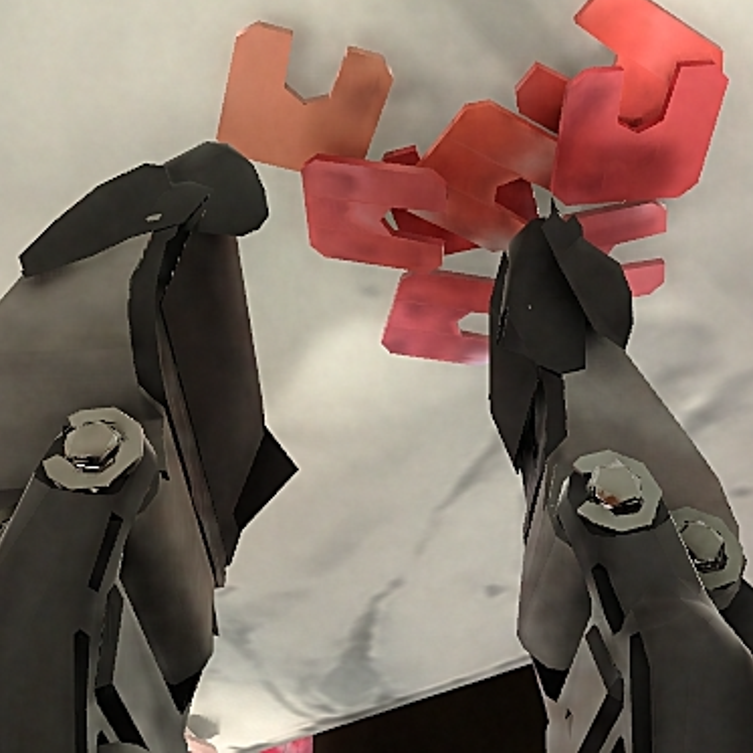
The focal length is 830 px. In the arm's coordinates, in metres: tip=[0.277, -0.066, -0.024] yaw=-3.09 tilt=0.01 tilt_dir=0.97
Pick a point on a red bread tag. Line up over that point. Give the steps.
Red bread tag: at (483, 142)
Going straight down, the gripper lands at: (380, 217)
Gap right in the image ≈ 0.015 m
Gap up in the image ≈ 0.014 m
Image right, in the arm's axes = (cos(yaw), sin(yaw)) = (cos(-3.09), sin(-3.09)) = (-0.999, -0.052)
Image up, in the arm's axes = (-sin(yaw), cos(yaw)) = (0.052, -0.999)
Move = gap right · image right + gap up · image up = 0.015 · (-0.999, -0.052) + 0.014 · (0.052, -0.999) = (-0.014, -0.015) m
Goal = tip + move = (0.277, -0.066) + (-0.014, -0.015) = (0.263, -0.081) m
Distance to move = √((-0.014)² + (-0.015)²) = 0.021 m
Lined up before moving (within 0.02 m)? 0.021 ≥ 0.02, so no
